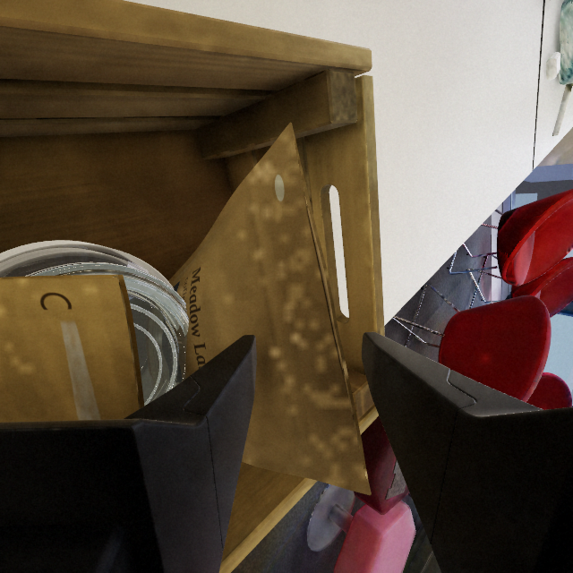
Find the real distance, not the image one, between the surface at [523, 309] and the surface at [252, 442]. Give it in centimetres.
185.7 cm
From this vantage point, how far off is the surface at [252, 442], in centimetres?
14.0 cm
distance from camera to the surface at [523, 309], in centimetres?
157.0 cm
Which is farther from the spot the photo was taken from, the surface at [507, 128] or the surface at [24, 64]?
the surface at [507, 128]
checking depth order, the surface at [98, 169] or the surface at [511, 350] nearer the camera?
the surface at [98, 169]
